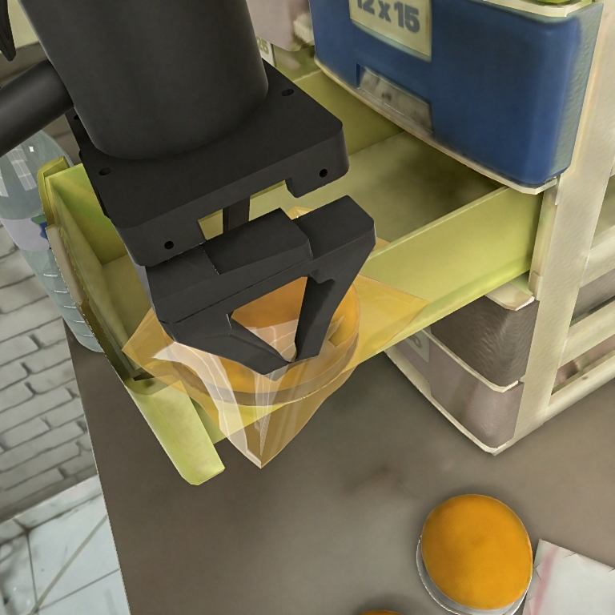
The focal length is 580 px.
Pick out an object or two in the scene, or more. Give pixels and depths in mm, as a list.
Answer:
- round yellow pastry (485, 556): 444 mm

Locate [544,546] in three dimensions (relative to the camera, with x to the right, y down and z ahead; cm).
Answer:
(19.2, 19.4, 47.3)

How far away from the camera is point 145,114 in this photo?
0.152m

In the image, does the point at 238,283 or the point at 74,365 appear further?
the point at 74,365

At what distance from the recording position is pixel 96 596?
127.4 cm

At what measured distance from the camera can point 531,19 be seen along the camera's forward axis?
0.269 m

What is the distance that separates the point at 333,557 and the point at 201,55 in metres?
0.449

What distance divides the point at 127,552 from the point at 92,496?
1.021 meters

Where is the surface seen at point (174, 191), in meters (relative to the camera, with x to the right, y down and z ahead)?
(-0.034, -0.029, 0.148)

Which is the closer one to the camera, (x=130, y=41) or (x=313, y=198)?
(x=130, y=41)

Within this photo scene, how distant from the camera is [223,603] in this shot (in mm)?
484

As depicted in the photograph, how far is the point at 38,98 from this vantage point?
0.509 ft

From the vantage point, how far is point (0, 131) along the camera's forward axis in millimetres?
156

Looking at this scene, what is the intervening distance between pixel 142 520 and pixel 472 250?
1.293 ft

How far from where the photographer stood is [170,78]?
5.76 inches

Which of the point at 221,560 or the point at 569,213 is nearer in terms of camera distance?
the point at 569,213

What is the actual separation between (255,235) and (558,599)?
0.423 m

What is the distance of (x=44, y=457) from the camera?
1360 millimetres
